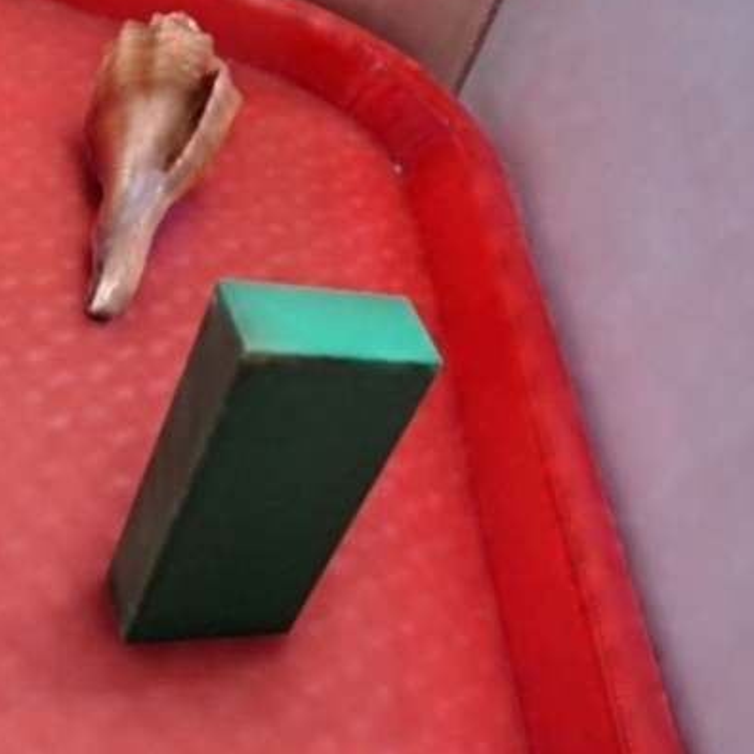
Side to side, the width of the green block near (249, 459) is about 3.1 cm.
Weighing the shell near (189, 96) against the green block near (249, 459) for camera distance, the nearer is the green block.
